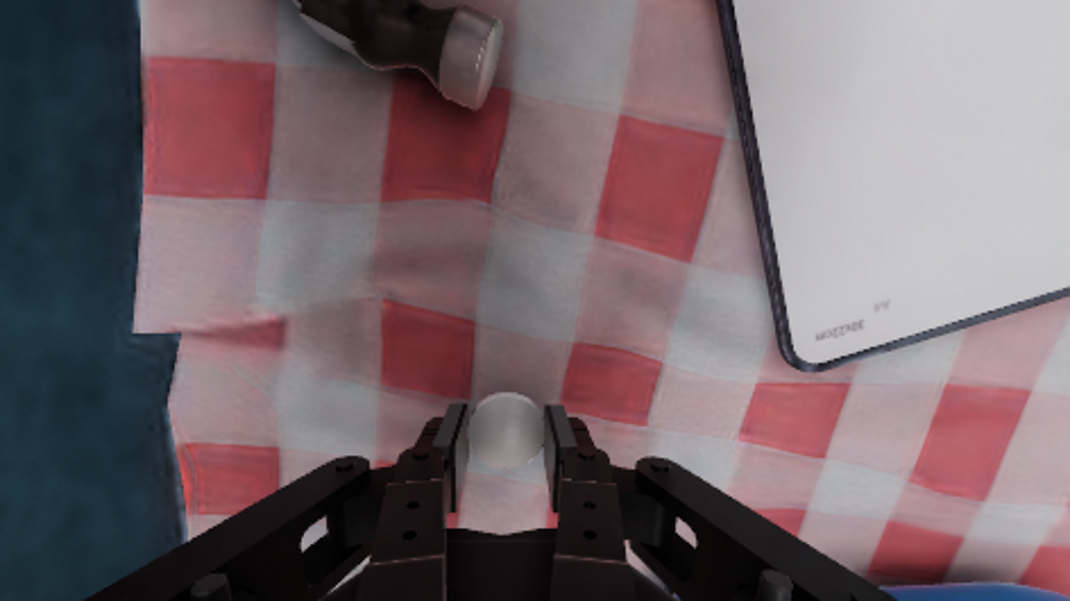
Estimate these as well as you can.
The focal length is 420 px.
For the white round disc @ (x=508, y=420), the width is 28 mm.
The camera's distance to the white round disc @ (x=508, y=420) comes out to 151 mm.
